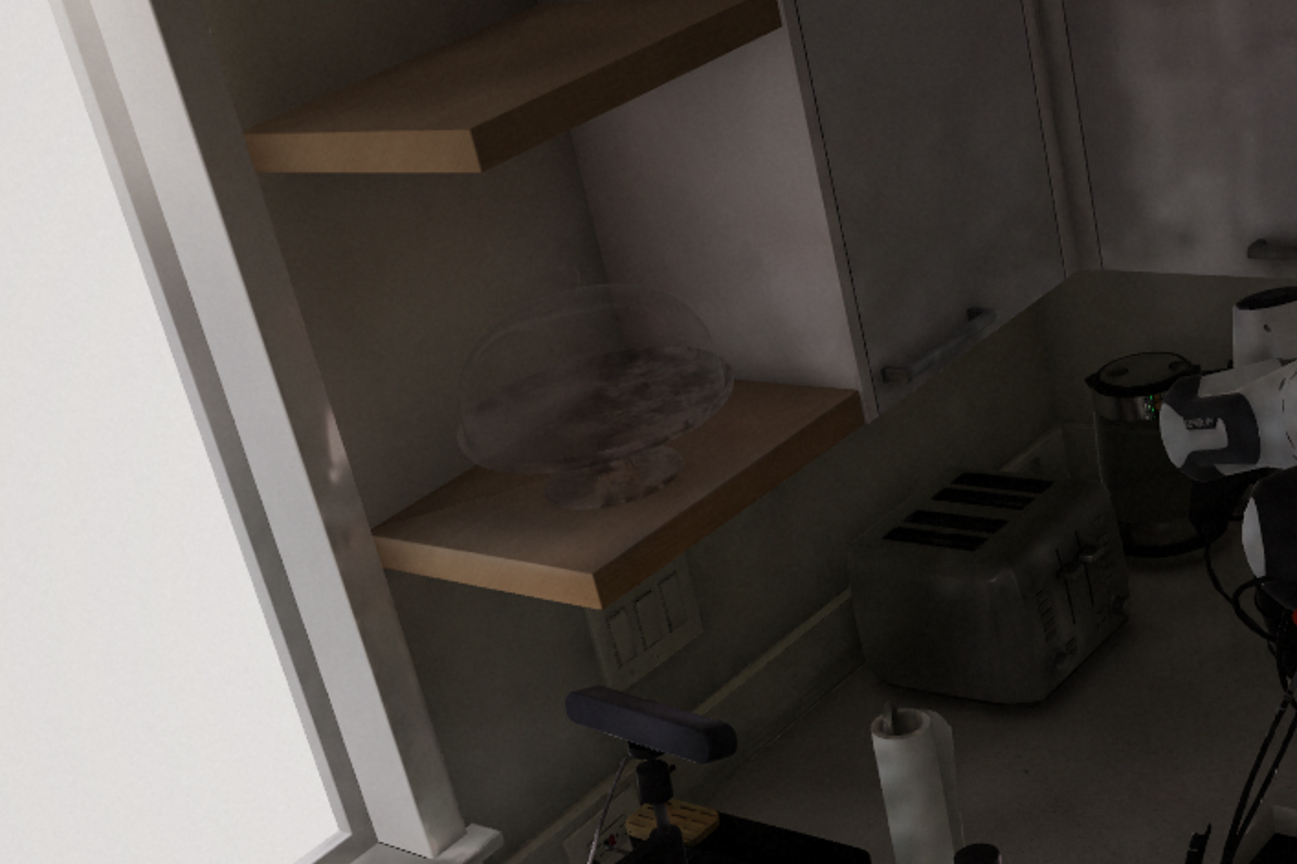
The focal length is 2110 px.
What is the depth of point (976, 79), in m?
2.262
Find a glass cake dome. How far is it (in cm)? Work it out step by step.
Pixel: (565, 376)
Edges: (459, 389), (705, 327)
Apparent span = sqrt((705 - 459)**2 + (389 - 327)**2) = 254 px
Actual span ~ 24.5 cm
Distance = focal length * actual span / apparent span = 2110 * 24.5 / 254 = 203.5 cm
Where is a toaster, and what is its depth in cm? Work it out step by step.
Pixel: (1004, 580)
Edges: (849, 573), (1133, 602)
Apparent span = sqrt((1133 - 849)**2 + (602 - 573)**2) = 285 px
Actual span ~ 35.8 cm
Distance = focal length * actual span / apparent span = 2110 * 35.8 / 285 = 265.0 cm
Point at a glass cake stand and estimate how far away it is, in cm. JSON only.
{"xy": [650, 465], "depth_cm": 210.6}
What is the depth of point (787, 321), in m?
2.201
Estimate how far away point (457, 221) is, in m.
2.178
